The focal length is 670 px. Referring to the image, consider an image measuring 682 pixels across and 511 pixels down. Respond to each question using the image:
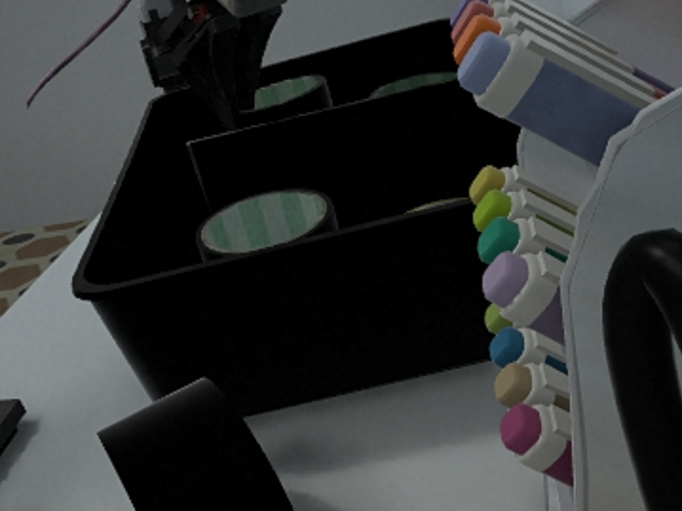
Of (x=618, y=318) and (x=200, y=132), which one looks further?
(x=200, y=132)

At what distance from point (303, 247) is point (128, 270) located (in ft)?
0.464

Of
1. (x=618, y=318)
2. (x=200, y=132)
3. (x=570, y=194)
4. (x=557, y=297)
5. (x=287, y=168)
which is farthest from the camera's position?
(x=200, y=132)

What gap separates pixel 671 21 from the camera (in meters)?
0.186

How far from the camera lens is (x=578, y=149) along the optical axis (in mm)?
135

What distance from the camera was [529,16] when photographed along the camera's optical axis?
15.8 cm

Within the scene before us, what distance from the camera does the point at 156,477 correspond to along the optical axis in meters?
0.229

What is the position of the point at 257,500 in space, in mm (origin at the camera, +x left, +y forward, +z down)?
(30, 233, 85)

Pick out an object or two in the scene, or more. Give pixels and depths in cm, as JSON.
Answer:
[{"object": "periwinkle blue highlighter", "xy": [567, 114], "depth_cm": 13.1}, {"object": "black tape roll", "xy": [230, 494], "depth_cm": 23.1}]

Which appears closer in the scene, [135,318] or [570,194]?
[570,194]

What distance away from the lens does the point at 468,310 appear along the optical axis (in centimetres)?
34.1

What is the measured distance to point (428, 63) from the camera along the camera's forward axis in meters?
0.663

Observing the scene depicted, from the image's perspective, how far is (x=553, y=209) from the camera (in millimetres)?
186

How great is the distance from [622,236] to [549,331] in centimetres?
3.0

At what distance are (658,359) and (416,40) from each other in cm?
57.9

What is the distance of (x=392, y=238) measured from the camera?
309 mm

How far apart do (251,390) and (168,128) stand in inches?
14.38

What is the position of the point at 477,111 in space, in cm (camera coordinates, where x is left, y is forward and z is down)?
(-9.2, 48.1, -10.0)
